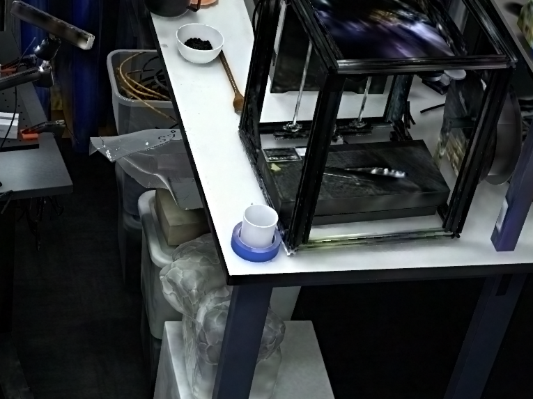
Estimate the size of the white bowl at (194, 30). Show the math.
Physical size ≈ 11.5 cm
Edges: (177, 43), (223, 43)
Size in pixels = 223 - 177 = 46 px
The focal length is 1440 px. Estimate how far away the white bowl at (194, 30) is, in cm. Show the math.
Depth = focal length * physical size / size in pixels = 1440 * 11.5 / 46 = 360.0 cm
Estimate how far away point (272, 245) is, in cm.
296.9
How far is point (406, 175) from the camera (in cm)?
311.4
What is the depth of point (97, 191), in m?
4.401
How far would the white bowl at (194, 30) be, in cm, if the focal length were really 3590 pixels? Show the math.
Depth = focal length * physical size / size in pixels = 3590 * 11.5 / 46 = 897.5 cm
